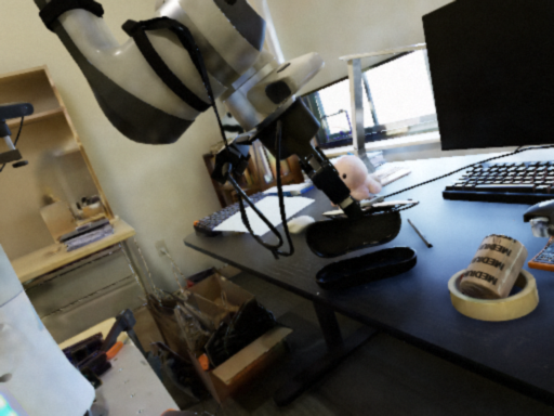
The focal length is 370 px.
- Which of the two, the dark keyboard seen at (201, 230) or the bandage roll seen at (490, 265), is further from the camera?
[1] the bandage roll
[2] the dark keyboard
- [2] the dark keyboard
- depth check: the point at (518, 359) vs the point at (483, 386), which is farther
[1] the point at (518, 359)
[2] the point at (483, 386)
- [2] the point at (483, 386)
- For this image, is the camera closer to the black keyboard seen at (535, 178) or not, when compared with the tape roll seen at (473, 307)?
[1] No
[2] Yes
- [1] No
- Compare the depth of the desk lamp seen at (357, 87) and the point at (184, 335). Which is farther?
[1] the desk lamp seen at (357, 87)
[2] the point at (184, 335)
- [2] the point at (184, 335)
